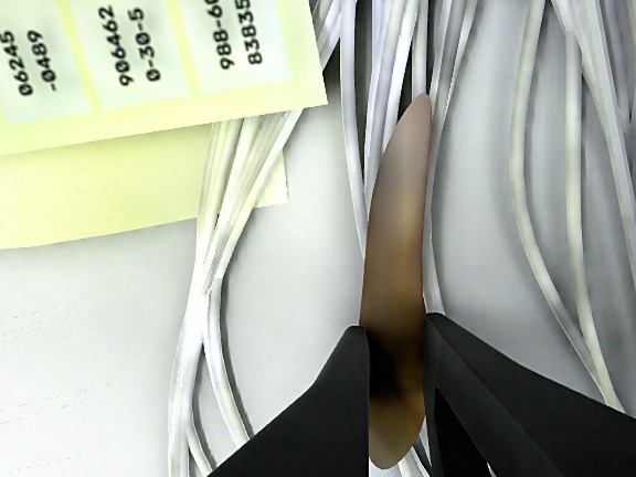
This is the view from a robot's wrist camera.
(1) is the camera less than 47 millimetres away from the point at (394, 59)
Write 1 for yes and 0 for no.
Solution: 0
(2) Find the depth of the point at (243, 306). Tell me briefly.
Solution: Measured from the camera, the point at (243, 306) is 122 millimetres away.
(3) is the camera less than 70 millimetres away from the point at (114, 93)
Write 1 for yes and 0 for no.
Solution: 0
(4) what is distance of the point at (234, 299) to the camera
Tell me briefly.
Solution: The z-distance from the camera to the point at (234, 299) is 121 millimetres.
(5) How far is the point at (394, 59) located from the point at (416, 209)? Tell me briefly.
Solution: From the point at (394, 59) to the point at (416, 209) it is 25 millimetres.
